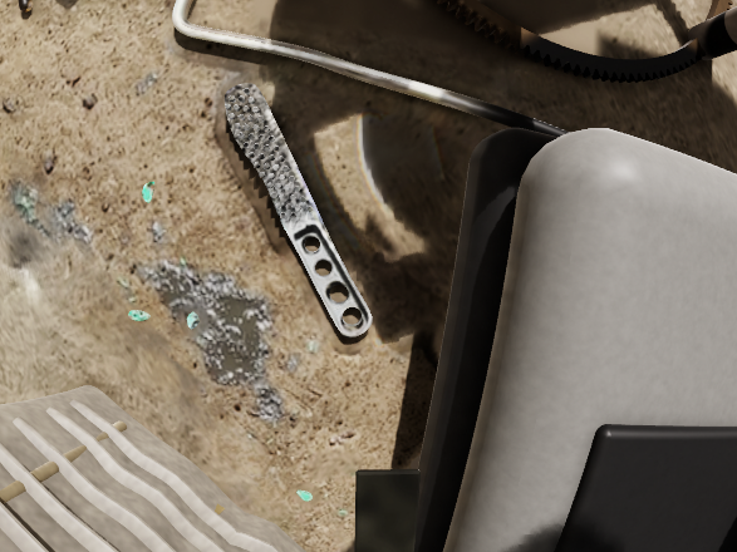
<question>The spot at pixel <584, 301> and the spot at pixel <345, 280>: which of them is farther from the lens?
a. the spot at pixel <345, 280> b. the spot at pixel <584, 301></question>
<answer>a. the spot at pixel <345, 280></answer>
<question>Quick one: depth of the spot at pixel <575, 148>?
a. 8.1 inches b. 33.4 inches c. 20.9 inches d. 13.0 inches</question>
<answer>a. 8.1 inches</answer>
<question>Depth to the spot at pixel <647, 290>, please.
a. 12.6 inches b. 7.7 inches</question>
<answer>b. 7.7 inches</answer>
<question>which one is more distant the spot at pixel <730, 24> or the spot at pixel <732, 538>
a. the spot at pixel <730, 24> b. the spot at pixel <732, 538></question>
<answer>a. the spot at pixel <730, 24></answer>
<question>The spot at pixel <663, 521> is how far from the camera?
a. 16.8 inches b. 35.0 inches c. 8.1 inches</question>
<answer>c. 8.1 inches</answer>
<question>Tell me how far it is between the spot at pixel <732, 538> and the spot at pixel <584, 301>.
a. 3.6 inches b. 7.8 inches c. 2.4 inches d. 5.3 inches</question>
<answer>b. 7.8 inches</answer>
